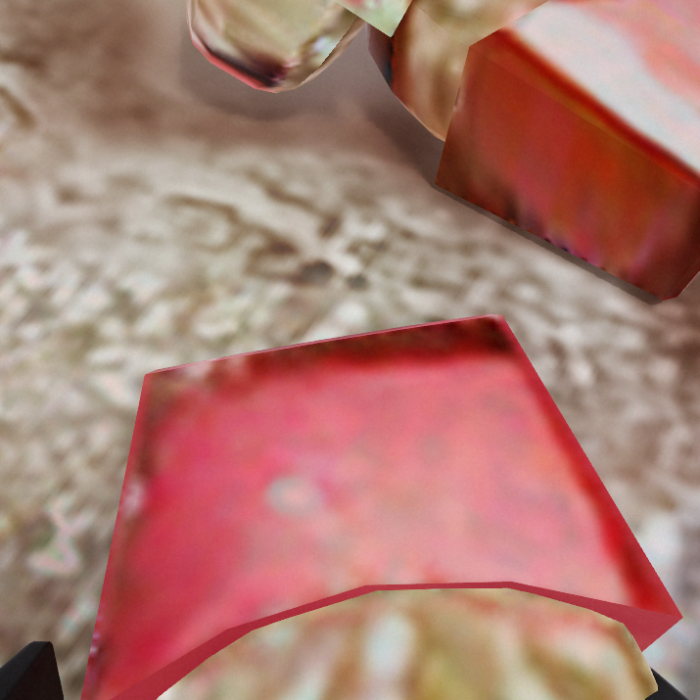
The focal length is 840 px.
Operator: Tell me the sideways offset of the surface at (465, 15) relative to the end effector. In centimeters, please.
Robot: right: 2.6 cm
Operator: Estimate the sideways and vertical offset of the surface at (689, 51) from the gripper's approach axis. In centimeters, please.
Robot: right: 6.3 cm, then up: 8.0 cm
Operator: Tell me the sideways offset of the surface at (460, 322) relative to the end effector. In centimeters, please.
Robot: right: 2.2 cm
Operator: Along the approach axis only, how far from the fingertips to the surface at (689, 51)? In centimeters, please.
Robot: 6.0 cm
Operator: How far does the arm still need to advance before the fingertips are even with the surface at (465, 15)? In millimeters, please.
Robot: 69 mm
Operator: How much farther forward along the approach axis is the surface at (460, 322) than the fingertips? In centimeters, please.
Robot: 2.7 cm
